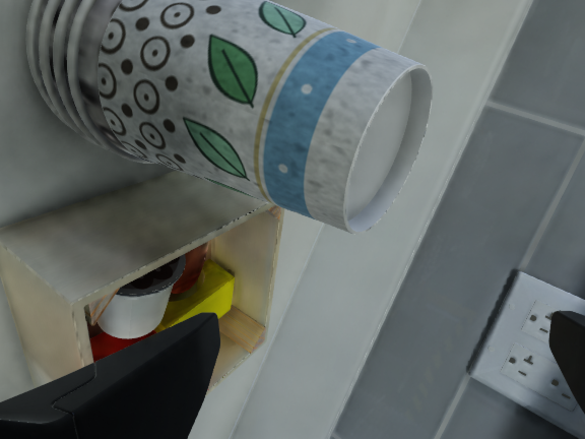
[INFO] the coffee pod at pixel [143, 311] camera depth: 21.9 centimeters.
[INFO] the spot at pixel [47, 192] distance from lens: 20.3 centimeters.
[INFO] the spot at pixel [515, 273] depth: 39.1 centimeters.
